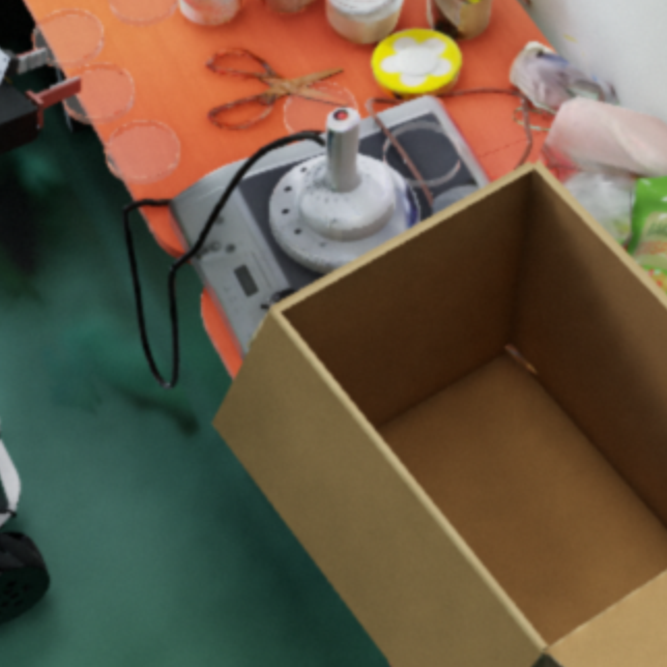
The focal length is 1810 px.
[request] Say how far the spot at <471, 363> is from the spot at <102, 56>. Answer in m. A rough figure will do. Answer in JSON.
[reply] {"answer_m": 0.6}
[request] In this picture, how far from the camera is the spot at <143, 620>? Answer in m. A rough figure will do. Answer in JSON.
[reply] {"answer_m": 2.6}
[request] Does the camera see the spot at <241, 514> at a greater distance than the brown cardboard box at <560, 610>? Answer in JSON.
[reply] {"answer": true}
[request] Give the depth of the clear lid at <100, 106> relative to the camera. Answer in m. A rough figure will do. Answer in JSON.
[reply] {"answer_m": 2.2}
